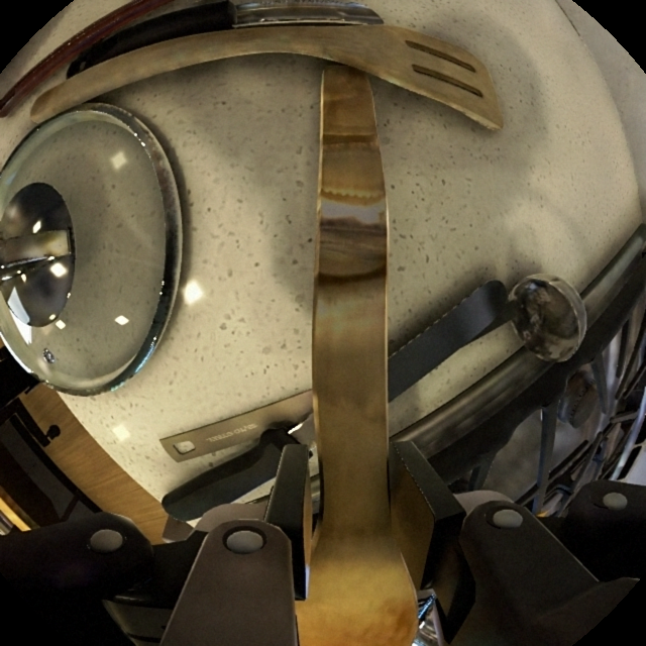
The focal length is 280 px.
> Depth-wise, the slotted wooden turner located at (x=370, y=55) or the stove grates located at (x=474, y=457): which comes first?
The slotted wooden turner is closest.
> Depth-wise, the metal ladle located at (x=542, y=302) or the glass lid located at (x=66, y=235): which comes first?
The glass lid is closest.
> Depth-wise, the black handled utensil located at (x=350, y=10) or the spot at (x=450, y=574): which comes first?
The spot at (x=450, y=574) is closest.
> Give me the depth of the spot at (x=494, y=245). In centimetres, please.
Depth: 15 centimetres.
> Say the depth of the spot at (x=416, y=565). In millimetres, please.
38 millimetres from the camera.
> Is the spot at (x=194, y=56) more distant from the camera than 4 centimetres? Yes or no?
yes
